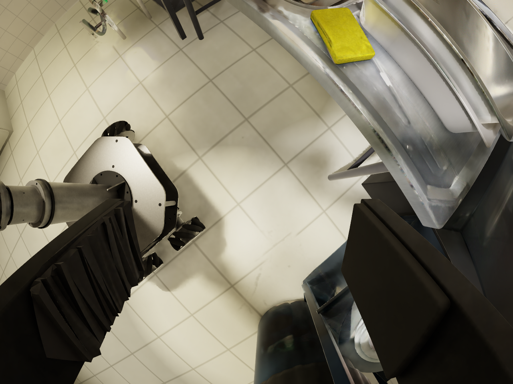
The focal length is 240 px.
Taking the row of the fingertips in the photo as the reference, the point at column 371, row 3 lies above it.
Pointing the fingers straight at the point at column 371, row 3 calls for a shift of 18 cm to the right and 22 cm up.
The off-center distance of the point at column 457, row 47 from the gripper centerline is 26 cm to the right.
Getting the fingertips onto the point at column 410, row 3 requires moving 21 cm to the right, 21 cm up and 21 cm forward.
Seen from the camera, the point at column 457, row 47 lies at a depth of 18 cm.
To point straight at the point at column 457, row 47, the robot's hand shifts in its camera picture up.
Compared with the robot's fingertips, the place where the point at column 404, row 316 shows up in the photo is lower.
